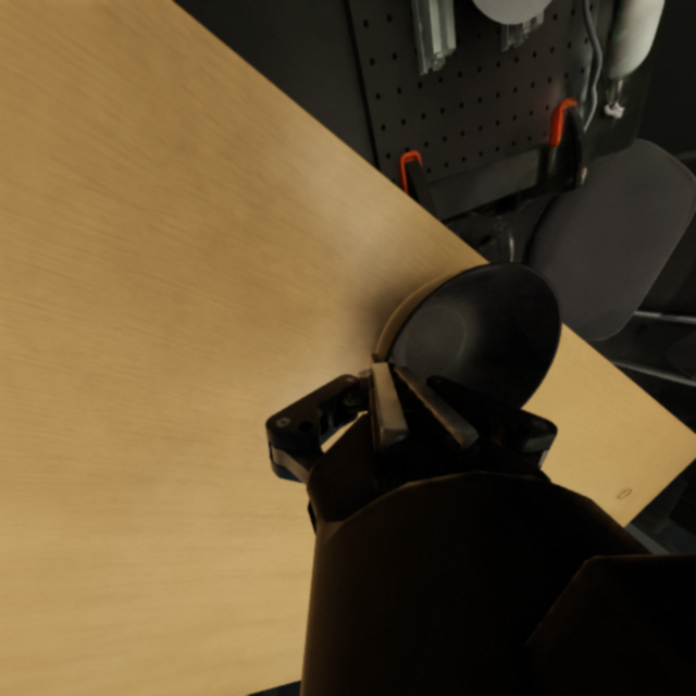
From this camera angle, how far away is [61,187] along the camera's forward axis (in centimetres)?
12.3

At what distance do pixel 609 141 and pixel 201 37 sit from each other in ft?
1.79

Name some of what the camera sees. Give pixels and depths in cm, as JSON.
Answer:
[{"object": "white gadget", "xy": [626, 40], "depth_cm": 25.0}]

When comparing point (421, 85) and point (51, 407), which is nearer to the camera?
point (51, 407)

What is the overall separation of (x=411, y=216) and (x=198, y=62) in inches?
6.54

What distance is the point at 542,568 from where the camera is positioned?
27 millimetres

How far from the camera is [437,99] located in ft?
0.76

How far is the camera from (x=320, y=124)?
0.471 ft

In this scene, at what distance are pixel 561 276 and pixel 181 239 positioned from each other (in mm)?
731

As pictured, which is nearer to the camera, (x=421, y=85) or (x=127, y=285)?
(x=127, y=285)

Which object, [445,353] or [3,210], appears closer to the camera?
[3,210]

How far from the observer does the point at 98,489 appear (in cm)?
19.2

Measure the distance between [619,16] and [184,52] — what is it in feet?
1.67

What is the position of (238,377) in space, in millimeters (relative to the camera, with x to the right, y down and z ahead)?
(-103, 28, 190)

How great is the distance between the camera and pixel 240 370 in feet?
0.62

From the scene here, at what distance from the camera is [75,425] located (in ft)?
0.56

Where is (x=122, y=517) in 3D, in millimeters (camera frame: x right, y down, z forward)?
(-233, 174, 209)

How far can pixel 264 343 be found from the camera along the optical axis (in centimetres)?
18.5
